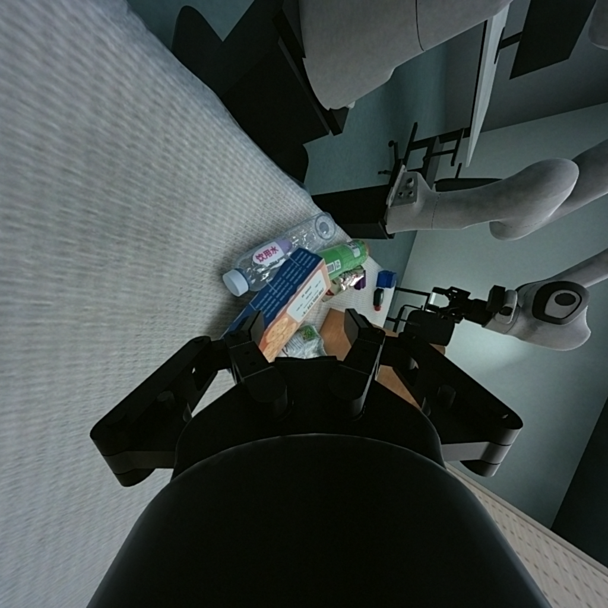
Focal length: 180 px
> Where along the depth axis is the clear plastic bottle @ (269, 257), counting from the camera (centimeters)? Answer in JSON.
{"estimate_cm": 25}
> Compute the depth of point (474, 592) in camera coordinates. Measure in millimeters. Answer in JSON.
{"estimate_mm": 18}
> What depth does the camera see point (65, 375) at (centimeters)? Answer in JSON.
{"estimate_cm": 17}
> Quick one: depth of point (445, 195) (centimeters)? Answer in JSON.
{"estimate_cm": 54}
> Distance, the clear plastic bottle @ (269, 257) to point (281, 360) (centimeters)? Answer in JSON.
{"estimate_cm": 19}
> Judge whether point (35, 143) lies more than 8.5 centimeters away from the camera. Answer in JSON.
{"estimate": true}
